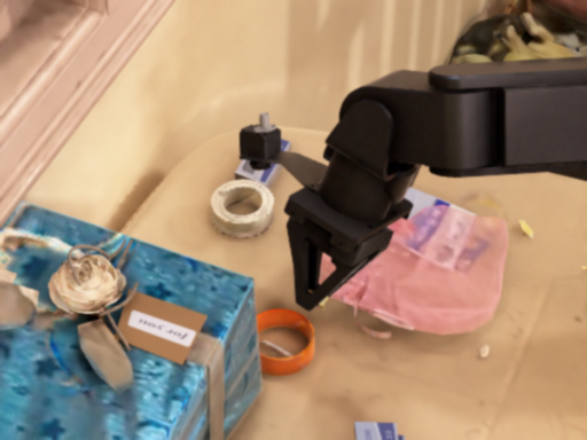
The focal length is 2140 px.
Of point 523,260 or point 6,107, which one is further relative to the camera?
point 523,260

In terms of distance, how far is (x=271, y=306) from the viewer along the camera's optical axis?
1.786 m

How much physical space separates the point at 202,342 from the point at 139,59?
359 millimetres

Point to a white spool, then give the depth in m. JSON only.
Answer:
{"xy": [247, 193], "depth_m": 1.864}

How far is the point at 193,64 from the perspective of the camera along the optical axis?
1967mm

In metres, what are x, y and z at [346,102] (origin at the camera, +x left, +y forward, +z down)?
(-0.040, 1.612, -0.089)

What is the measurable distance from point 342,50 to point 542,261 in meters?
0.623

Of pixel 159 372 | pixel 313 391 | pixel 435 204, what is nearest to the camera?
pixel 159 372

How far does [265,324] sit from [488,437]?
8.30 inches

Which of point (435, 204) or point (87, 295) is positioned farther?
point (435, 204)

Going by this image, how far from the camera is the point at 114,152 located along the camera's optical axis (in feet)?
6.077

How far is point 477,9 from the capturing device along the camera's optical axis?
289.4 cm

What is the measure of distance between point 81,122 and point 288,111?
0.550 metres

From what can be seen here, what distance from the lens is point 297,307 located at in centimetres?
178.5

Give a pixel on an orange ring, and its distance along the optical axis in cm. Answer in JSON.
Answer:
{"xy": [295, 360], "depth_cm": 172.2}

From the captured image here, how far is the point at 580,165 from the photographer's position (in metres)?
1.601

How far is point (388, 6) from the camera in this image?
2.496m

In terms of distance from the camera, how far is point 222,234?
1846 millimetres

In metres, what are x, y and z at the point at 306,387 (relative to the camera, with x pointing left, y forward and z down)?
(-0.011, 1.723, 0.135)
